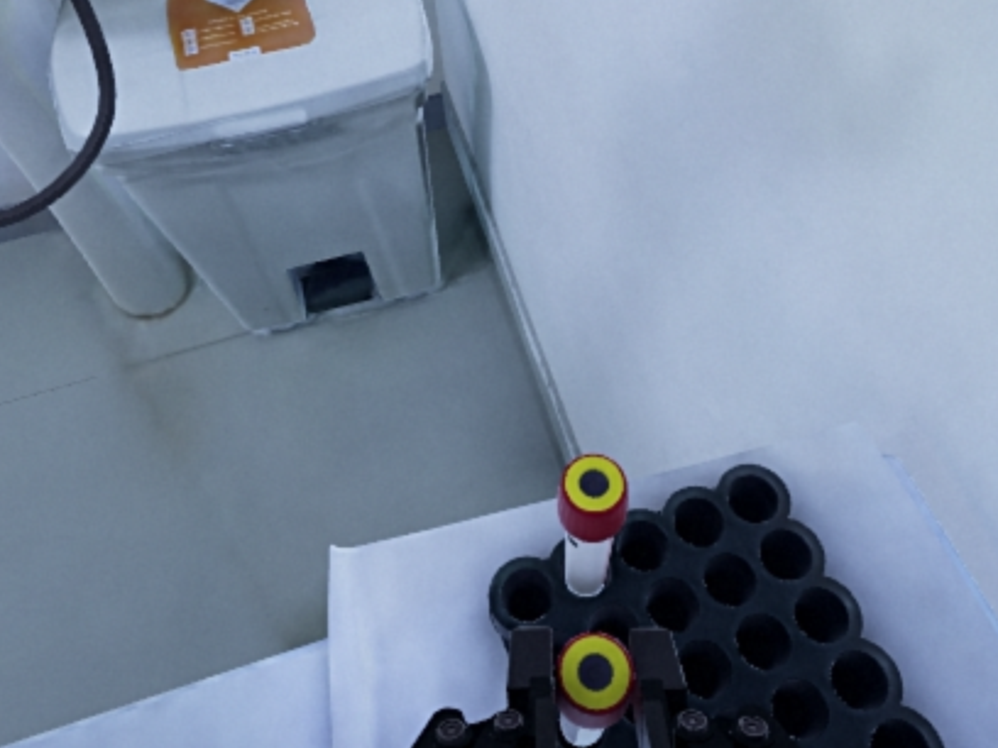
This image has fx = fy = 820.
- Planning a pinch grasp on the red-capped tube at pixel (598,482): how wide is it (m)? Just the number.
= 0.016
